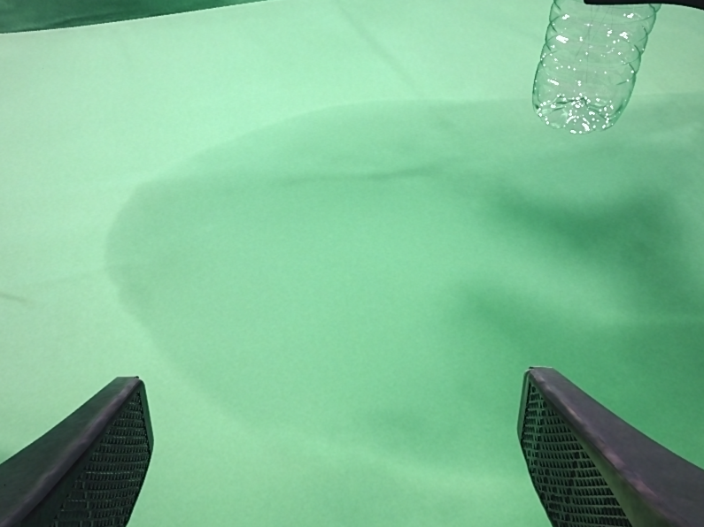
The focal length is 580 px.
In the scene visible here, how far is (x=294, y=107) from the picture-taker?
1.544ft

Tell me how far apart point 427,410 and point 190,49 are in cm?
42.6

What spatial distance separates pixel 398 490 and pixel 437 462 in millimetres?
22

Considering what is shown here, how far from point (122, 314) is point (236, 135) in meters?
0.181

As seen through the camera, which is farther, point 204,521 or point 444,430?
point 444,430

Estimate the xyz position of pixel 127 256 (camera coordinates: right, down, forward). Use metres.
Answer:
(-0.136, -0.004, 0.350)

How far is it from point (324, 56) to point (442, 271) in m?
0.286

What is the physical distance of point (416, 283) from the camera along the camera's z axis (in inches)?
13.12

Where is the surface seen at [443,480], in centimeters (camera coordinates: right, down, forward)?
(4.0, 9.5, 25.1)

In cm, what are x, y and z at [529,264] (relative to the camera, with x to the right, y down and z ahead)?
(10.6, 0.1, 34.3)

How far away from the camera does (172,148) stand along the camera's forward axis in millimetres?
430

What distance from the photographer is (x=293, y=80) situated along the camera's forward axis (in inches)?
19.74

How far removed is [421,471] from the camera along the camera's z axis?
0.833ft

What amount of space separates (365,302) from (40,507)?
0.243m

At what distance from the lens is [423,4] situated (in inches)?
24.21

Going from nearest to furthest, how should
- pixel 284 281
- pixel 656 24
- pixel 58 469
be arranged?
1. pixel 58 469
2. pixel 284 281
3. pixel 656 24

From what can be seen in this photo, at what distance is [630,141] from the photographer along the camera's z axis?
43.3cm

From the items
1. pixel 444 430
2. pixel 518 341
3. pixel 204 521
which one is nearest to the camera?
pixel 204 521

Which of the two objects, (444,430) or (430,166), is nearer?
(444,430)

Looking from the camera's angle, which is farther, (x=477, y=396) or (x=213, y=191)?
(x=213, y=191)

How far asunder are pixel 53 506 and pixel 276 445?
178mm

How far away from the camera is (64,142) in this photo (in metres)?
0.437

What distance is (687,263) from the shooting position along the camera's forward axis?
343 mm
